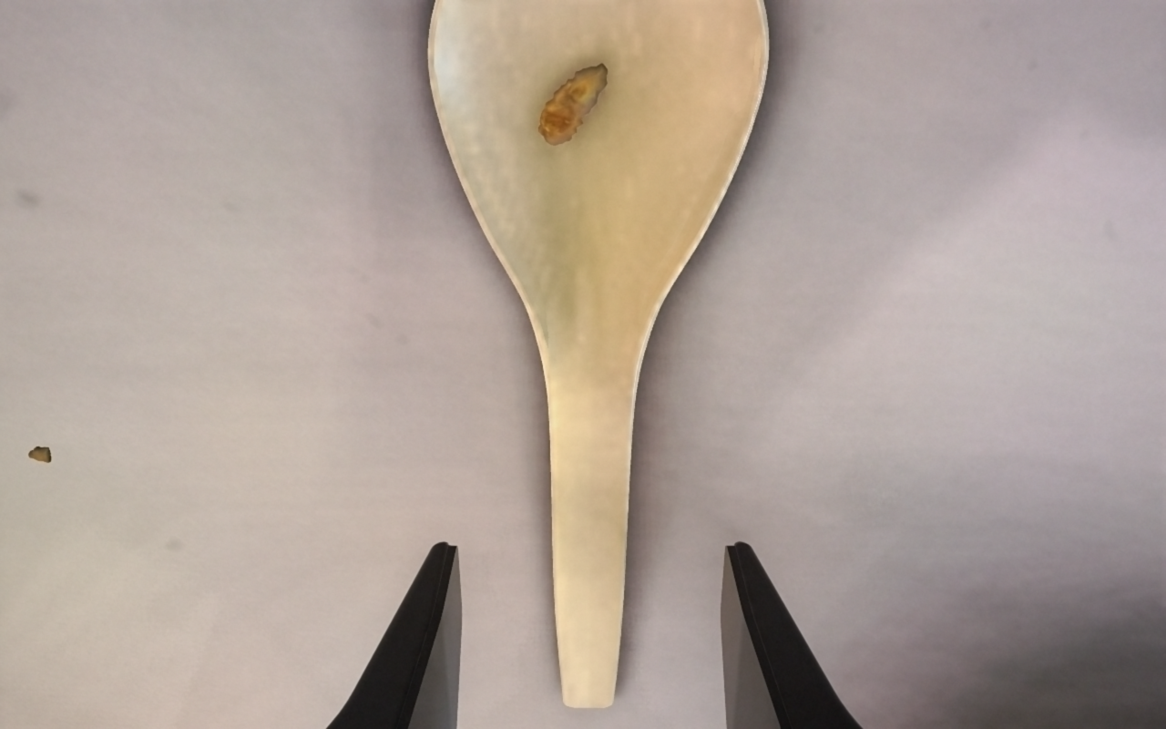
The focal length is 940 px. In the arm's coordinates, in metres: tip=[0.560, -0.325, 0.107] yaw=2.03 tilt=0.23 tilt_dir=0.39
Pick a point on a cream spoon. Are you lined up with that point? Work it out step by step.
Cream spoon: at (589, 90)
Spot straight below the gripper: (592, 474)
Gap right in the picture ≈ -0.001 m
Gap up in the picture ≈ 0.054 m
Picture right, in the arm's axes = (cos(yaw), sin(yaw)) = (cos(2.03), sin(2.03)) = (-0.443, 0.896)
Picture up, in the arm's axes = (-sin(yaw), cos(yaw)) = (-0.896, -0.443)
Move = gap right × picture right + gap up × picture up = -0.001 × (-0.443, 0.896) + 0.054 × (-0.896, -0.443) = (-0.048, -0.025) m
Goal = tip + move = (0.560, -0.325) + (-0.048, -0.025) = (0.512, -0.350) m
Distance to move = √((-0.048)² + (-0.025)²) = 0.054 m
Lined up (within 0.02 m)? 0.054 ≥ 0.02, so no
